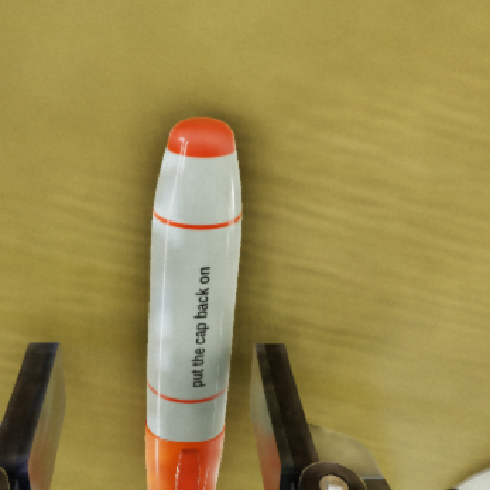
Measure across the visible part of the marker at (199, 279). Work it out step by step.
True size: about 2.0 cm
Endpoints: (149, 278), (237, 281)
Apparent size = sqrt((237 - 149)^2 + (281 - 278)^2) = 88 px
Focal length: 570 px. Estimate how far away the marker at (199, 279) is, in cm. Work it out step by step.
Depth = focal length * true size / apparent size = 570 * 2.0 / 88 = 13.0 cm
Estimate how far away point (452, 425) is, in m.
0.175
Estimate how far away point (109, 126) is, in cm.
12.3
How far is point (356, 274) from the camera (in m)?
0.144
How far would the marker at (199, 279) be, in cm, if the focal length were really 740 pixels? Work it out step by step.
Depth = focal length * true size / apparent size = 740 * 2.0 / 88 = 16.8 cm
